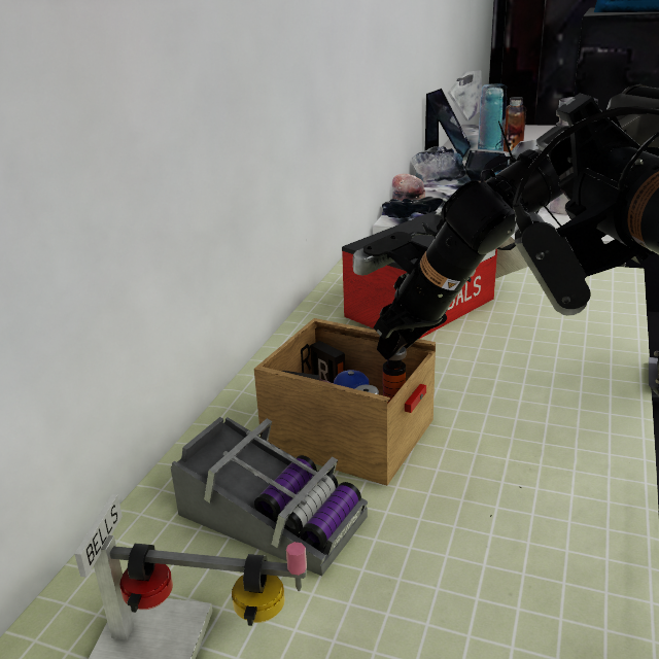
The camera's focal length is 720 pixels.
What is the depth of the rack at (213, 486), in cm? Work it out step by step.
True size ~ 10.9 cm
Edge pixels: (246, 543), (285, 452)
Size in the image = sqrt((285 - 246)**2 + (543 - 452)**2) = 99 px
Distance from the camera = focal length * true size / size in the image = 720 * 10.9 / 99 = 79.3 cm
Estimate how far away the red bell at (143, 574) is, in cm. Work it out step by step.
True size ~ 5.8 cm
Edge pixels: (137, 543), (151, 608)
Size in the image = sqrt((151 - 137)**2 + (608 - 543)**2) = 66 px
Distance from the camera = focal length * true size / size in the image = 720 * 5.8 / 66 = 63.3 cm
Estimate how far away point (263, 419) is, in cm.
93.9
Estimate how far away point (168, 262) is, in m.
0.914
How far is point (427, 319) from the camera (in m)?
0.850
